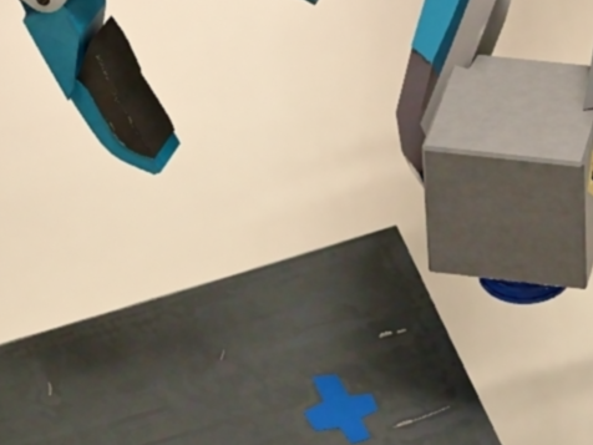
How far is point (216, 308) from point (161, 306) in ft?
0.082

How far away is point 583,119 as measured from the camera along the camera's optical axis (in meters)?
1.457

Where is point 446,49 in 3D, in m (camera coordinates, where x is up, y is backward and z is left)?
(0.076, -1.507, -0.066)

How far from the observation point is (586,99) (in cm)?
146.3

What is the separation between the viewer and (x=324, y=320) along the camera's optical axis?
1.565 meters

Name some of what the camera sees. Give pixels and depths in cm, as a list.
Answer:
- cube [531, 220]: 145.9 cm

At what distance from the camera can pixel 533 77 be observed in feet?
4.862

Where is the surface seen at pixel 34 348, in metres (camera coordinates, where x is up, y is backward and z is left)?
(-0.057, -1.552, 0.119)

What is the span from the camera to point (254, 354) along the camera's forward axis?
5.097ft

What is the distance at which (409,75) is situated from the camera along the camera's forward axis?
1.496 metres

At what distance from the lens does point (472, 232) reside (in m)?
1.472

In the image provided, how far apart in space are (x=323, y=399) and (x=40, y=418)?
5.00 inches

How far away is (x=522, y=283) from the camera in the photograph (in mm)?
1504

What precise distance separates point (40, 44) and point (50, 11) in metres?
0.018
